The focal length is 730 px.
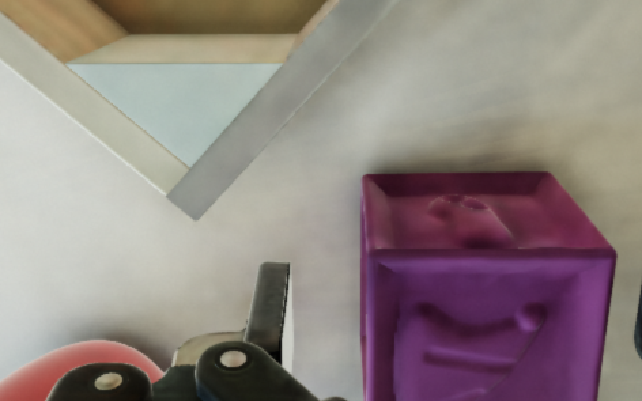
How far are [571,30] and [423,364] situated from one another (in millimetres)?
97

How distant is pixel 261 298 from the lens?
139 millimetres

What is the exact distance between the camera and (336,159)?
0.676ft

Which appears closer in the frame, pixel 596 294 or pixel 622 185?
pixel 596 294

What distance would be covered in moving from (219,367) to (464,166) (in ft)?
0.377

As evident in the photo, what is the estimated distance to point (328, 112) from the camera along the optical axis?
0.201 m

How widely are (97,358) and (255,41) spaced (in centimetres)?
9.8

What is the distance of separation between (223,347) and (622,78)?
0.454 ft

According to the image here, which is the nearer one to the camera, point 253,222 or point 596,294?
point 596,294

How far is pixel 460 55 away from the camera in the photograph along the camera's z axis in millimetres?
196

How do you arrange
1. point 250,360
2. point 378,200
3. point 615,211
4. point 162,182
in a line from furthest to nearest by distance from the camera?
1. point 615,211
2. point 378,200
3. point 162,182
4. point 250,360

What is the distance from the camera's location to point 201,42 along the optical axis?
17.2 centimetres

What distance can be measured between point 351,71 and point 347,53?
2.23 inches

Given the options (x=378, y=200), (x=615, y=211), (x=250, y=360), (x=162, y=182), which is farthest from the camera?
(x=615, y=211)

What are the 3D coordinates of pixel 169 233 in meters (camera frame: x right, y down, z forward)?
(-0.045, 0.010, 0.214)

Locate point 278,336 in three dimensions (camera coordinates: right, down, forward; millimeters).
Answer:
(-7, 23, 125)

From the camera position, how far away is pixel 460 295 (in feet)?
0.536

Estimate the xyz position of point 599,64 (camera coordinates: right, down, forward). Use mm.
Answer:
(75, -37, 196)

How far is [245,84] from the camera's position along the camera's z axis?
14.4cm

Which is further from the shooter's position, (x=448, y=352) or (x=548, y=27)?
(x=548, y=27)

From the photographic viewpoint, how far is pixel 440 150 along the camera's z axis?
8.05 inches

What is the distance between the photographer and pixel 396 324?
166 mm
